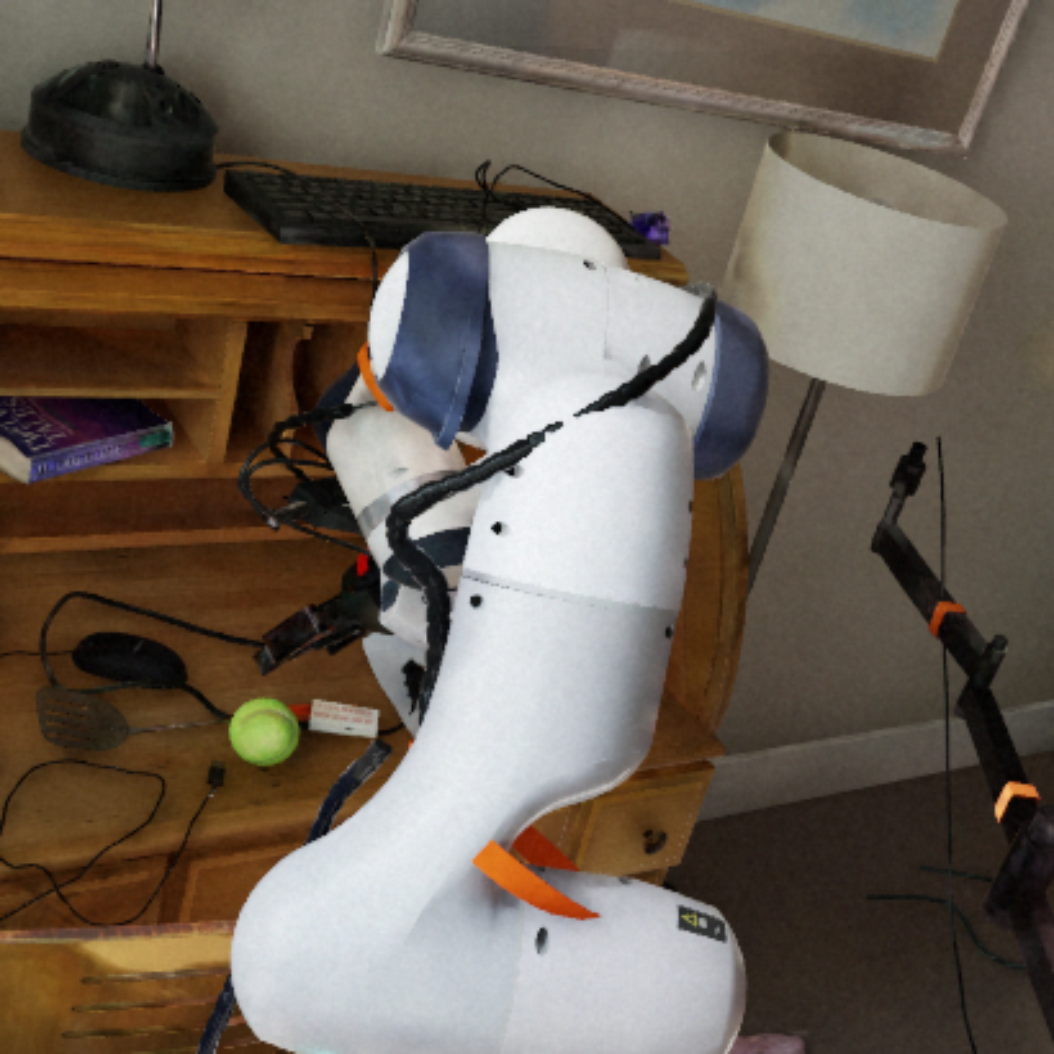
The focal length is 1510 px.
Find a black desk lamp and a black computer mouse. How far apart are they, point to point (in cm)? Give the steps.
Black desk lamp: pixel (134, 122), depth: about 142.0 cm
Black computer mouse: pixel (111, 659), depth: about 145.0 cm
Gap across the image: about 50.9 cm
Depth gap = 145.0 - 142.0 = 3.0 cm
Distance = sqrt(gap across the image^2 + depth gap^2) = sqrt(50.9^2 + 3.0^2) = 51.0 cm
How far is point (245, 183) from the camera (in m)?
1.440
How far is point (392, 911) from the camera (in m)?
0.693
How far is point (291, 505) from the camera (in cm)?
123.6
